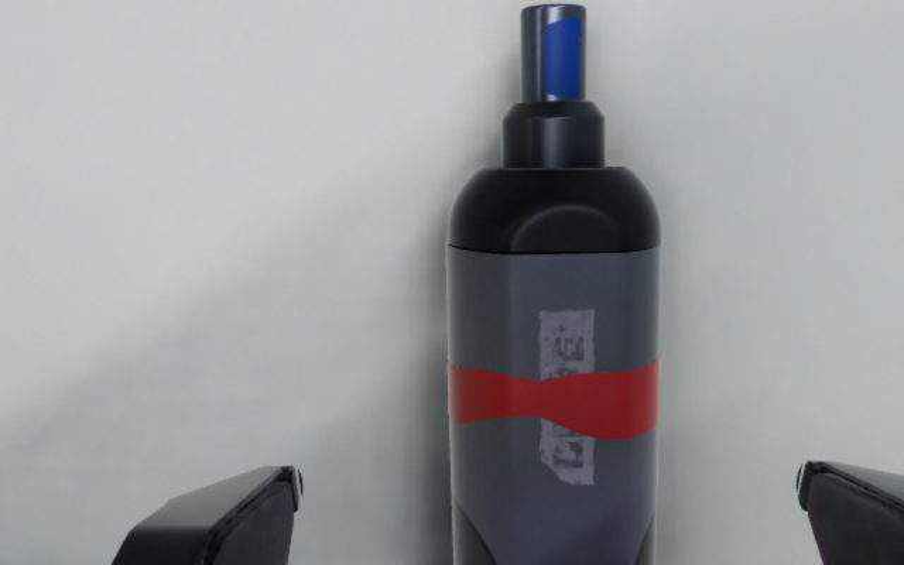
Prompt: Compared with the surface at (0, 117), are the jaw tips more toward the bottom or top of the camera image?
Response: bottom

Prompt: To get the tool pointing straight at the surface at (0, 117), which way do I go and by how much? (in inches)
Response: left: 3.6, up: 1.0

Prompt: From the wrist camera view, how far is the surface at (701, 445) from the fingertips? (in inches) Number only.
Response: 3.0

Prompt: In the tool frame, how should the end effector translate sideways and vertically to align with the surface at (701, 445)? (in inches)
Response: right: 1.3, down: 1.4

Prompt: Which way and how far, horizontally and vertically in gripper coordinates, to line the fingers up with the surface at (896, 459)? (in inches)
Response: right: 2.8, down: 1.6

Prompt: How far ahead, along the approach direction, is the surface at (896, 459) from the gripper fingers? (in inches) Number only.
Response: 2.4

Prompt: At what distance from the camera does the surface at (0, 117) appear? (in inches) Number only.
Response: 6.2

